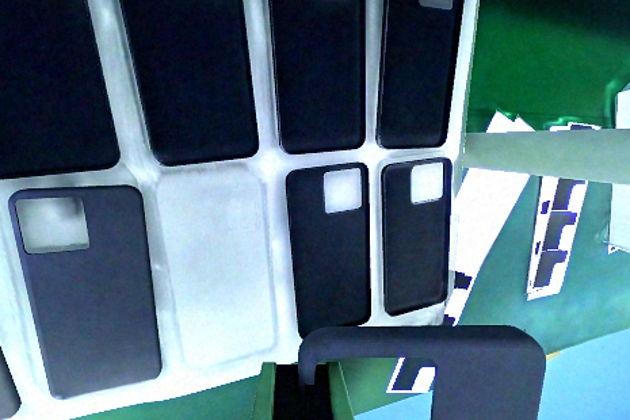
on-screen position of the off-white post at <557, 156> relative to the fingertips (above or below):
above
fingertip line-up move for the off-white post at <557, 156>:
right: 234 mm, up: 39 mm
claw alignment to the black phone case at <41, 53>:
left: 166 mm, up: 117 mm
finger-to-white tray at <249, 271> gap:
154 mm
